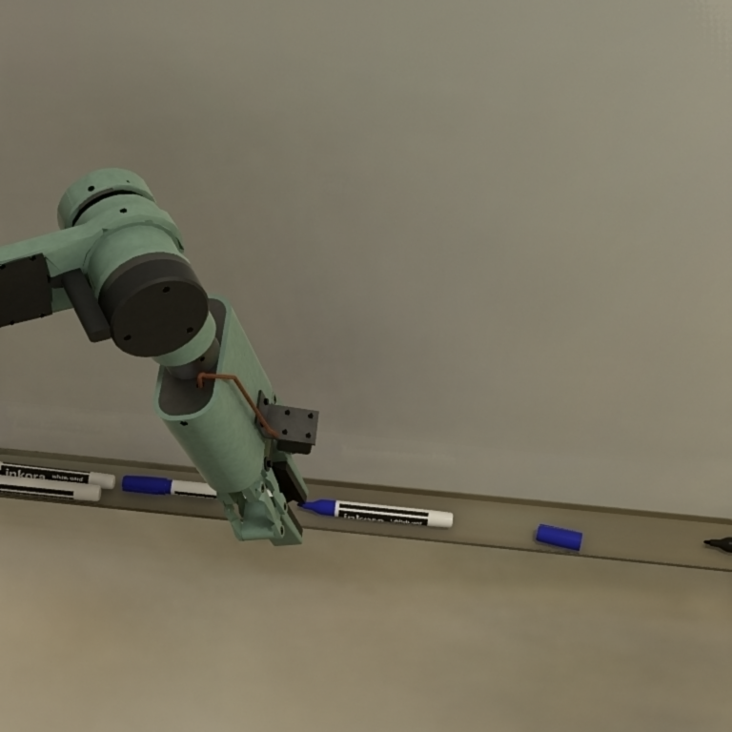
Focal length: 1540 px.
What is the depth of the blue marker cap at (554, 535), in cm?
120.5
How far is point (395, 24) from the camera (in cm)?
101.2
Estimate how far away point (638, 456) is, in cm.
124.2
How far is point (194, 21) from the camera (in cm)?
102.1
